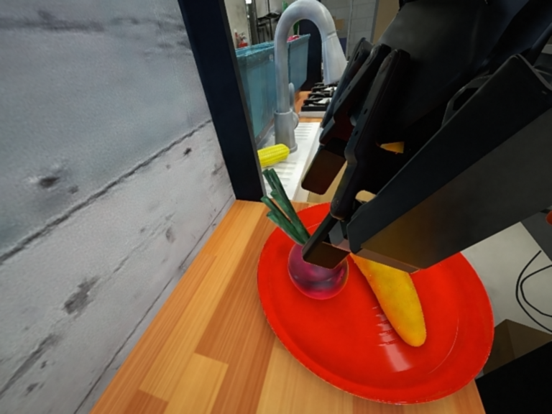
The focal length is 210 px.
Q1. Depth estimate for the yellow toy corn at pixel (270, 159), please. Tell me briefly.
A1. Depth: 37.4 centimetres.

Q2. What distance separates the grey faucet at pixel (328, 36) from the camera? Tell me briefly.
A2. It's about 27.8 centimetres away.

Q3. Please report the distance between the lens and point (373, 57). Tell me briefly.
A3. Point (373, 57) sits about 9.8 centimetres away.

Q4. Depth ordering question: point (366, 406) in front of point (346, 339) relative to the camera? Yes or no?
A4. Yes

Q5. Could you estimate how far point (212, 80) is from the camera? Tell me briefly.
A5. The depth is 21.8 centimetres.

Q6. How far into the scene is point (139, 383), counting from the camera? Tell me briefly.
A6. Looks like 15.7 centimetres.

